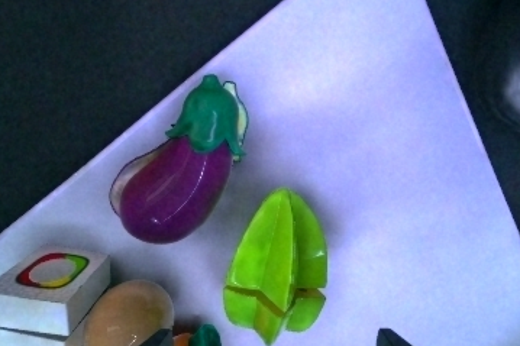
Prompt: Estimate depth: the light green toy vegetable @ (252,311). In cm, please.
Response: Roughly 12.6 cm

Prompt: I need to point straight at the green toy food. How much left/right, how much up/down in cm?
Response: Right by 0.2 cm, up by 2.9 cm

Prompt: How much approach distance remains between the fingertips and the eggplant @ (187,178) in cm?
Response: Roughly 2.4 cm

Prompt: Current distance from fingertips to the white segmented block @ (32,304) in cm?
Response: Roughly 11.0 cm

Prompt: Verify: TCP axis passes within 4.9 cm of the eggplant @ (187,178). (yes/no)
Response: No

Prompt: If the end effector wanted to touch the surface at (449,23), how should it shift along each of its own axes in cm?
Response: Right by 7.8 cm, up by 11.3 cm, forward by 6.4 cm

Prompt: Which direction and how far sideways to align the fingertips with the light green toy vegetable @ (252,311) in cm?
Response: Left by 1.1 cm

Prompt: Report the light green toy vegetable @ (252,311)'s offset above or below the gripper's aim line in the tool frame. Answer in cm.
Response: Down by 1.1 cm

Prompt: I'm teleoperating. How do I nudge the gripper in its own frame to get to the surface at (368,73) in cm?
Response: Right by 4.1 cm, up by 9.3 cm, forward by 5.5 cm

